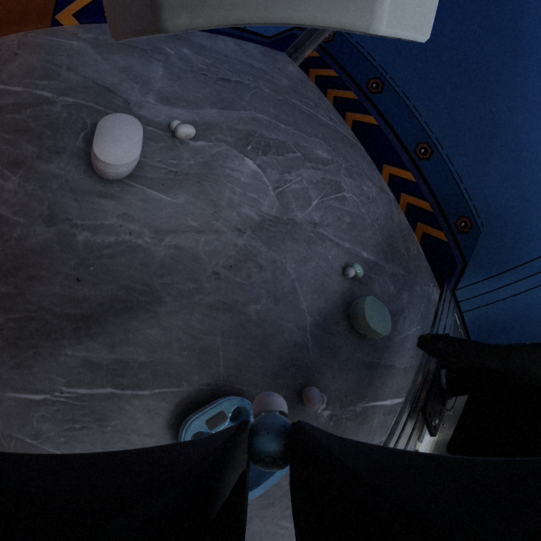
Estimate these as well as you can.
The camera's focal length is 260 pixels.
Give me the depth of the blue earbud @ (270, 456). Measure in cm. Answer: Approximately 6.5 cm.
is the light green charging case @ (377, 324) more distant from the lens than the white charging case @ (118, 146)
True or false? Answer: true
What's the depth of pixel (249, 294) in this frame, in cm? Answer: 22.0 cm, roughly.
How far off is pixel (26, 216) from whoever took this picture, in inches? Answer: The camera is 5.0 in from pixel (26, 216).
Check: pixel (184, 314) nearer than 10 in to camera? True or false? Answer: true
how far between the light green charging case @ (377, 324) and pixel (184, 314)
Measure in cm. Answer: About 20.3 cm apart.
